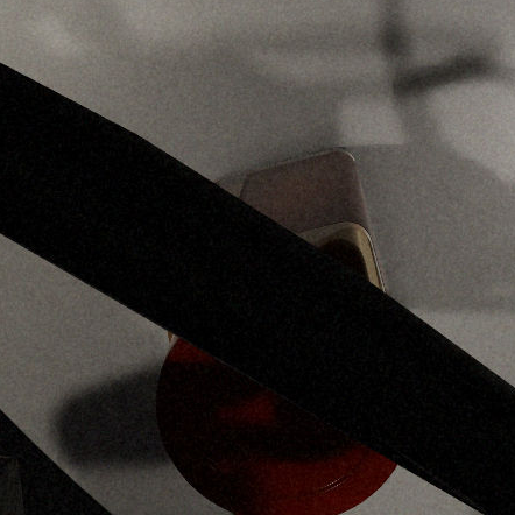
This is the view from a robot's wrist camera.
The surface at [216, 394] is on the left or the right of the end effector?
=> left
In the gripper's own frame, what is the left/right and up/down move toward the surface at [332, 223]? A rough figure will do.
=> 0.00m right and 0.03m up
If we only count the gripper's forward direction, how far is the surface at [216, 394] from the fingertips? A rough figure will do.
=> about 0.01m
